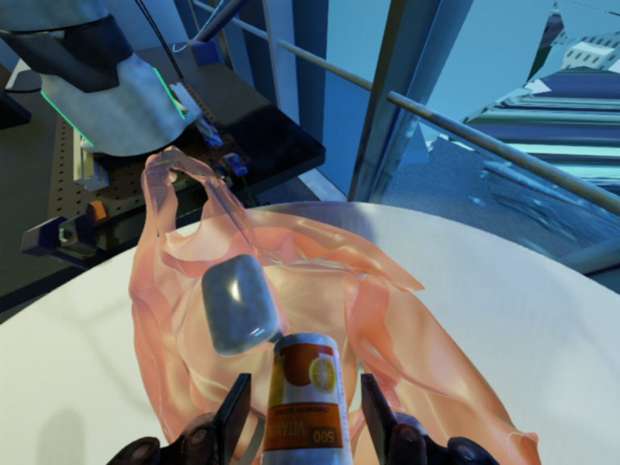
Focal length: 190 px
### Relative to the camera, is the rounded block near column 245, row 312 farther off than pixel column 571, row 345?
no

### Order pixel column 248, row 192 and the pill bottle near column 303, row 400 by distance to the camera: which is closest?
pill bottle near column 303, row 400

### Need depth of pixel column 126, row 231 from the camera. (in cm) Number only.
27.9

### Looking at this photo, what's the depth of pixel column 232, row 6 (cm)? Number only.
50.6

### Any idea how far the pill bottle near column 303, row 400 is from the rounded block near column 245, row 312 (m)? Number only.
0.066

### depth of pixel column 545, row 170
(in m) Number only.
0.538

